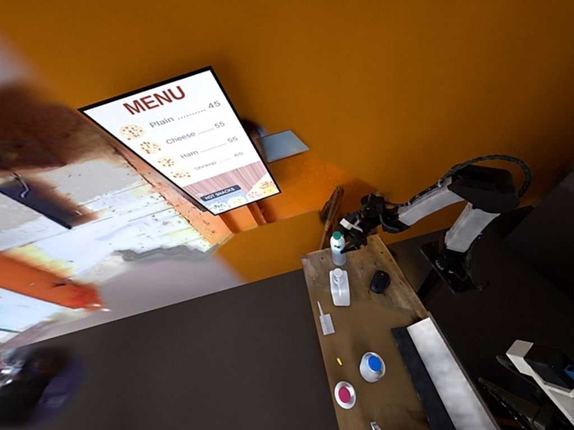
Q: I'd like the distance from the camera to the point at (570, 383). [cm]
A: Roughly 21.4 cm from the viewpoint.
Q: Under 40 cm from the camera, the bottle at (341, 260)? Yes or no?
A: no
Q: How far is the flat rectangular panel at (444, 406) from where the picture was taken (cm)?
A: The camera is 50.6 cm from the flat rectangular panel at (444, 406).
Q: What's the distance to the black mouse at (380, 280) from the camera position (cm)?
A: Roughly 73.1 cm from the viewpoint.
